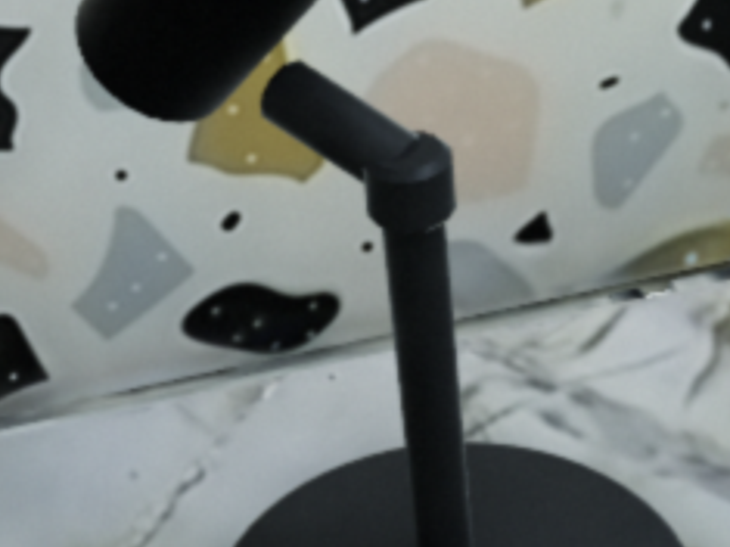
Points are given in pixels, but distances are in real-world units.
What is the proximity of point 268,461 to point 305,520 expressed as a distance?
0.049 meters

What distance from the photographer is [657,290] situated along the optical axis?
643 mm

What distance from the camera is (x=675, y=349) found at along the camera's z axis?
54.3 cm

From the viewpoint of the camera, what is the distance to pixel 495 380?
0.539 metres

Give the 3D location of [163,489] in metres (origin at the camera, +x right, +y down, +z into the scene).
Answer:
(-0.053, 0.057, 0.515)

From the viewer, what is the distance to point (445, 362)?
1.327 feet

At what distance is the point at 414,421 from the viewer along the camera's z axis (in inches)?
16.26

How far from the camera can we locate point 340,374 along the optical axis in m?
0.547

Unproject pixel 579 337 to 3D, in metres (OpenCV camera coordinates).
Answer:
(0.060, 0.018, 0.551)

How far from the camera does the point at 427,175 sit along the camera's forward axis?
0.375 metres

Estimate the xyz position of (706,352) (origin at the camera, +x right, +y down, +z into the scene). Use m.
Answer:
(0.093, 0.022, 0.541)

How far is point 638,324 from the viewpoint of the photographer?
1.816 ft

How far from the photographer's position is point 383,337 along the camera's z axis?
2.084 ft

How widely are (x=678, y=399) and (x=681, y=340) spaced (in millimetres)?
25
